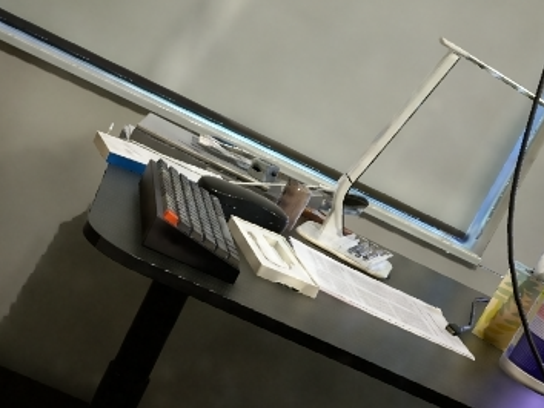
Along the optical axis, what's the offset from the white box seen at 288,267 to the grey rectangular slab seen at 163,134?
Answer: 0.4 meters
Along the optical axis, what's the offset from the white desk lamp seen at 381,140 to the point at 9,49?
Answer: 0.3 meters
Along the optical axis, what's the offset from the point at 510,252 to the grey keyboard seen at 200,240?
Answer: 0.4 meters
How far does the camera sit from the point at 429,52?
Answer: 2.1 meters
For this image, determine the depth of the white printed paper seen at 424,325.
Answer: 1.5 meters
how far is the white desk lamp seen at 381,140 from the grey rectangular slab seen at 163,134 in real life
Answer: 0.4 meters
